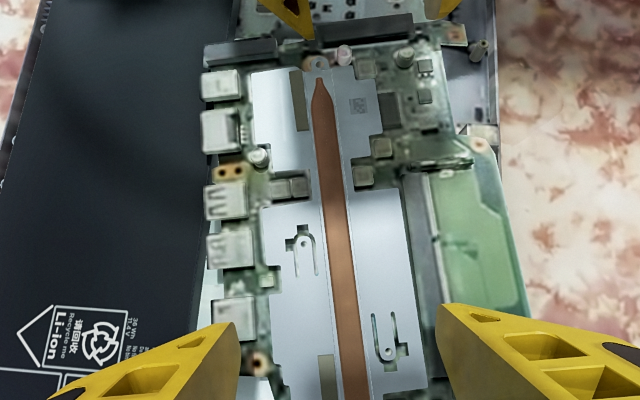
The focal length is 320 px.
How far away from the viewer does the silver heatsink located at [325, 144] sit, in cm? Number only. 11.8
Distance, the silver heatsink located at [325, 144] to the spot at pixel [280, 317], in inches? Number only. 2.5
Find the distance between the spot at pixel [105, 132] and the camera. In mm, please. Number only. 134
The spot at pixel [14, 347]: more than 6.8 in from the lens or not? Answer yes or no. no
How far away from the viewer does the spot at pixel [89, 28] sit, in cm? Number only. 14.6
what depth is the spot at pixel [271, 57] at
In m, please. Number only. 0.130
